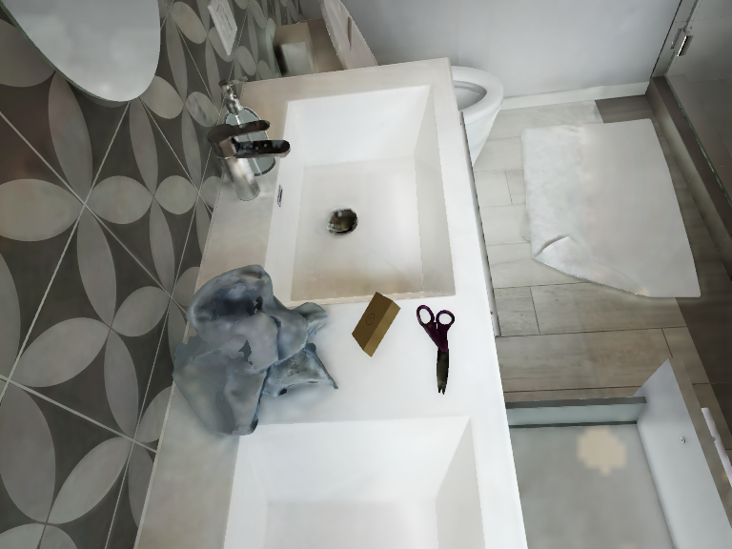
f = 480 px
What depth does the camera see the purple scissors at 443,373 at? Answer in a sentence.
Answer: Measured from the camera, the purple scissors at 443,373 are 68cm away.
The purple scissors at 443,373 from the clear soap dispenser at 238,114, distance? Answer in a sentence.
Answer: A straight line from the purple scissors at 443,373 to the clear soap dispenser at 238,114 would be 59cm long.
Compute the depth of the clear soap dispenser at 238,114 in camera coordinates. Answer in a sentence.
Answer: From the lens, the clear soap dispenser at 238,114 is about 89cm away.
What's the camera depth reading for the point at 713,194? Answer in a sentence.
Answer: The depth at the point at 713,194 is 176cm.
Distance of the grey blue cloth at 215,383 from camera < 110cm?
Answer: Yes
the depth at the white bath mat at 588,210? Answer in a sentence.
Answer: The camera sees the white bath mat at 588,210 at a depth of 190cm.
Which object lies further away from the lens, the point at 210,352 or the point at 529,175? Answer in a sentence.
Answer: From the camera's viewpoint, the farther of the point at 210,352 and the point at 529,175 is the point at 529,175.
